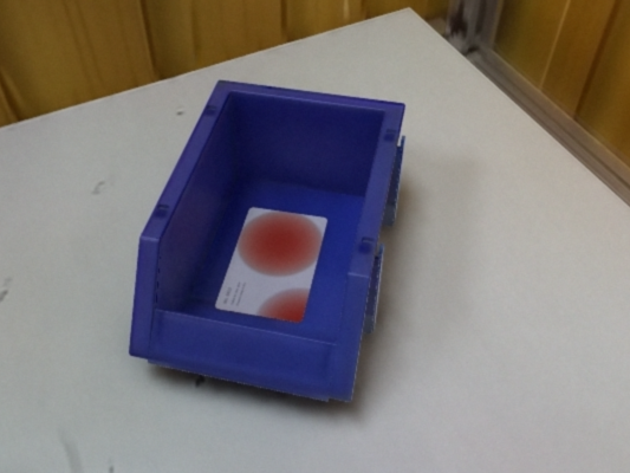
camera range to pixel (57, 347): 16in
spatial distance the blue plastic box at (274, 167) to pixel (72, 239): 6in
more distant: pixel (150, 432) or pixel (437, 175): Pixel (437, 175)
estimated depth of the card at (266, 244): 18in
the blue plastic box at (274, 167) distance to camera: 19in
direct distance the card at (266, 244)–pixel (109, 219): 4in
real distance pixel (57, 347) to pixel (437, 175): 11in
